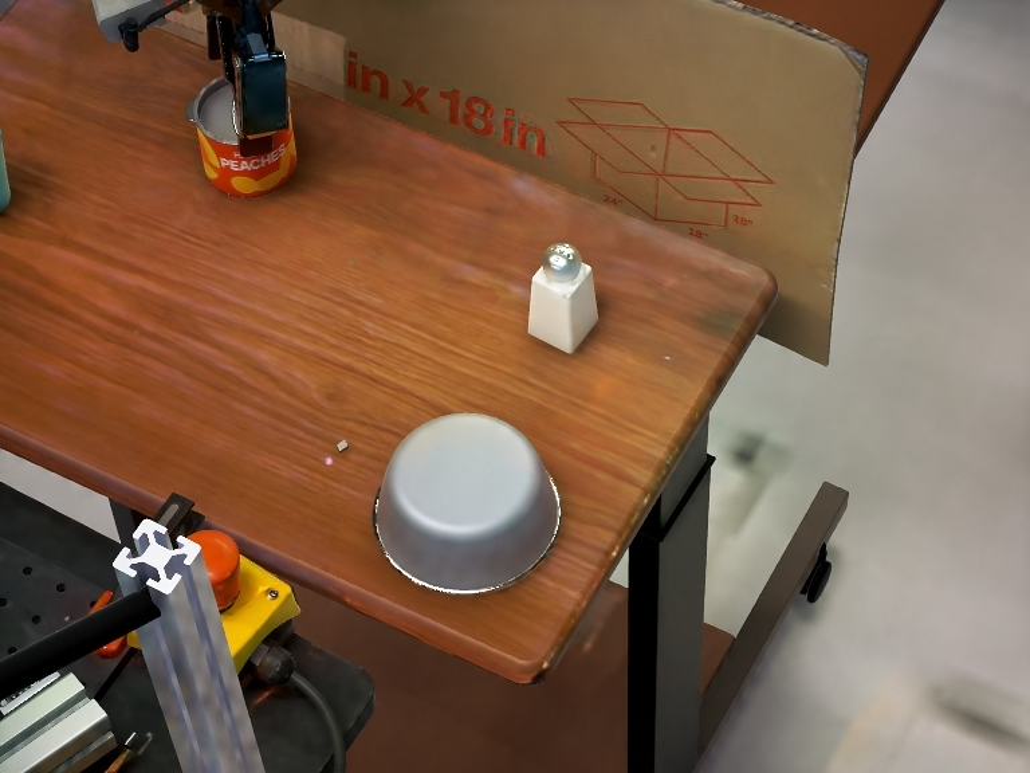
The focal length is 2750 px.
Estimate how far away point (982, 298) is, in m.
2.763
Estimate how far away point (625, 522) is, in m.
1.717
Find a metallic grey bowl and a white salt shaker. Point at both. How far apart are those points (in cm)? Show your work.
Metallic grey bowl: at (464, 530), depth ≈ 165.9 cm
White salt shaker: at (549, 318), depth ≈ 177.6 cm
Difference across the image ≈ 14.1 cm
Depth difference = 177.6 - 165.9 = 11.7 cm
Straight-line distance = √(difference across the image² + depth difference²) = √(14.1² + 11.7²) = 18.3 cm
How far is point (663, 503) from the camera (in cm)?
193.5
